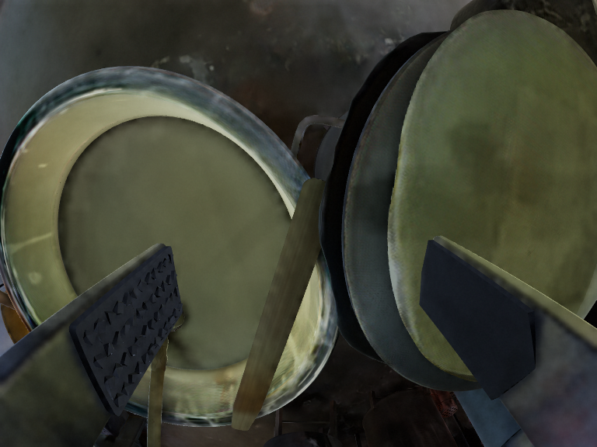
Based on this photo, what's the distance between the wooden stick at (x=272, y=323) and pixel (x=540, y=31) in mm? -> 440 mm
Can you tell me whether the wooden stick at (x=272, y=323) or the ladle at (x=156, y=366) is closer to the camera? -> The wooden stick
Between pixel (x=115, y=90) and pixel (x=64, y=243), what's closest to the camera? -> Pixel (x=115, y=90)
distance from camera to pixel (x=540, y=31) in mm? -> 160 mm
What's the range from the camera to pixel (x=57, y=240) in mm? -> 420 mm
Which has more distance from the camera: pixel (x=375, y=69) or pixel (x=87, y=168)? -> Pixel (x=87, y=168)
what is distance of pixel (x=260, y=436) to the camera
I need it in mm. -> 1353 mm
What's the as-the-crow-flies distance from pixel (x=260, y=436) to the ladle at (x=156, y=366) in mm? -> 1379 mm
